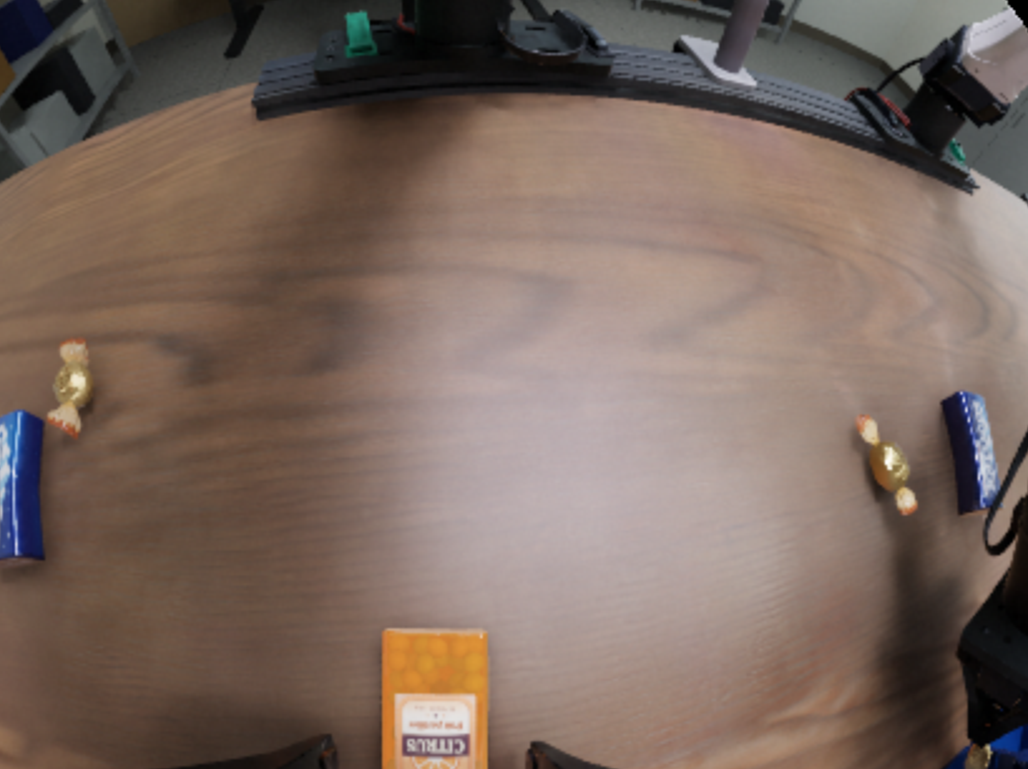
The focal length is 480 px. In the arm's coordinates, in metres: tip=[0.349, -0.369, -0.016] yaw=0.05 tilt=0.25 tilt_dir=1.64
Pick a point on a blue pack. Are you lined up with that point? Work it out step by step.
Blue pack: pixel (1, 448)
Spot straight below the gripper: (432, 748)
Error right in the picture: about -0.224 m
Error up in the picture: about 0.104 m
Picture right, in the arm's axes = (cos(yaw), sin(yaw)) = (cos(0.05), sin(0.05)) = (0.999, 0.050)
Picture up, in the arm's axes = (-sin(yaw), cos(yaw)) = (-0.050, 0.999)
Move = error right * picture right + error up * picture up = -0.224 * (0.999, 0.050) + 0.104 * (-0.050, 0.999) = (-0.229, 0.093) m
New position = tip + move = (0.349, -0.369) + (-0.229, 0.093) = (0.120, -0.276) m
Distance to move = sqrt((-0.229)^2 + 0.093^2) = 0.247 m
Lined up (within 0.02 m)? 0.247 >= 0.02, so no
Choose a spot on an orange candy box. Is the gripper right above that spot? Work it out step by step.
Orange candy box: pixel (426, 669)
Spot straight below the gripper: (432, 748)
Error right in the picture: about -0.002 m
Error up in the picture: about 0.030 m
Picture right, in the arm's axes = (cos(yaw), sin(yaw)) = (cos(0.05), sin(0.05)) = (0.999, 0.050)
Picture up, in the arm's axes = (-sin(yaw), cos(yaw)) = (-0.050, 0.999)
Move = error right * picture right + error up * picture up = -0.002 * (0.999, 0.050) + 0.030 * (-0.050, 0.999) = (-0.003, 0.030) m
New position = tip + move = (0.349, -0.369) + (-0.003, 0.030) = (0.346, -0.339) m
Distance to move = sqrt((-0.003)^2 + 0.030^2) = 0.030 m
Lined up (within 0.02 m)? 0.030 >= 0.02, so no
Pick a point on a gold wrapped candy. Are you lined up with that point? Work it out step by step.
Gold wrapped candy: pixel (880, 456)
Spot straight below the gripper: (432, 748)
Error right in the picture: about 0.225 m
Error up in the picture: about 0.103 m
Picture right, in the arm's axes = (cos(yaw), sin(yaw)) = (cos(0.05), sin(0.05)) = (0.999, 0.050)
Picture up, in the arm's axes = (-sin(yaw), cos(yaw)) = (-0.050, 0.999)
Move = error right * picture right + error up * picture up = 0.225 * (0.999, 0.050) + 0.103 * (-0.050, 0.999) = (0.220, 0.114) m
New position = tip + move = (0.349, -0.369) + (0.220, 0.114) = (0.569, -0.255) m
Distance to move = sqrt(0.220^2 + 0.114^2) = 0.248 m
Lined up (within 0.02 m)? 0.248 >= 0.02, so no
